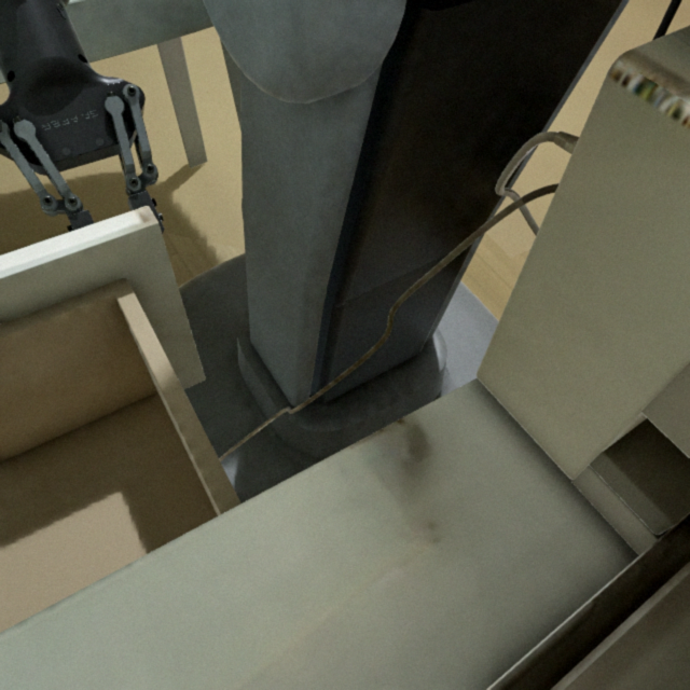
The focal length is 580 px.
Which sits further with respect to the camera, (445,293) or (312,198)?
(445,293)

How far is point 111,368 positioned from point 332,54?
23.0 centimetres

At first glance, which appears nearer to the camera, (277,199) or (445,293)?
(277,199)

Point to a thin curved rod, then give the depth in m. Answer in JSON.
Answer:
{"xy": [569, 140], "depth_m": 0.228}

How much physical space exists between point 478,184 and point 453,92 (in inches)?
5.08

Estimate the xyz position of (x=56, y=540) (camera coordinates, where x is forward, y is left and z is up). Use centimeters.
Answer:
(34.9, 17.2, -11.7)

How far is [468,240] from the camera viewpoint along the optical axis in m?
0.269

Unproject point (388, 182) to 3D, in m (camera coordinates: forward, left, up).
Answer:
(0.358, -0.027, 0.100)

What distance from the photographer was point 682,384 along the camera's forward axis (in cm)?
14.0

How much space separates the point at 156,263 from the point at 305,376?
300 mm

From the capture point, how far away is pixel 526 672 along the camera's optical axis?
14.6 centimetres

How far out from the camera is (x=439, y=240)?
48.9cm

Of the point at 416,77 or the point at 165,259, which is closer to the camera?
the point at 416,77

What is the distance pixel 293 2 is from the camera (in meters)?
0.225

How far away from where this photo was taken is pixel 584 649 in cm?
15.0

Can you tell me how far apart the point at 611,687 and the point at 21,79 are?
1.281ft

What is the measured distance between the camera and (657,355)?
0.142m

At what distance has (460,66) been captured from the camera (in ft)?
0.972
